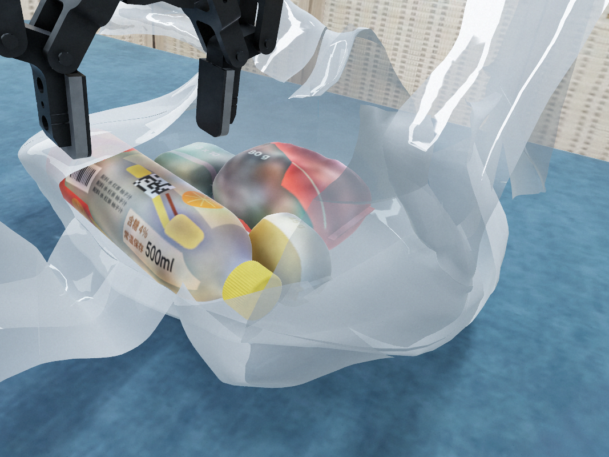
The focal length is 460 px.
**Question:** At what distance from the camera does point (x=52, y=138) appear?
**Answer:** About 20 centimetres from the camera.

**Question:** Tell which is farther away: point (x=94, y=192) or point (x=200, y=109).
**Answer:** That would be point (x=94, y=192).

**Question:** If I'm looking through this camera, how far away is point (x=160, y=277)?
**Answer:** Roughly 27 centimetres from the viewpoint.

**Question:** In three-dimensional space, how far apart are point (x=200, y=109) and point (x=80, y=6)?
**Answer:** Roughly 9 centimetres in a straight line.

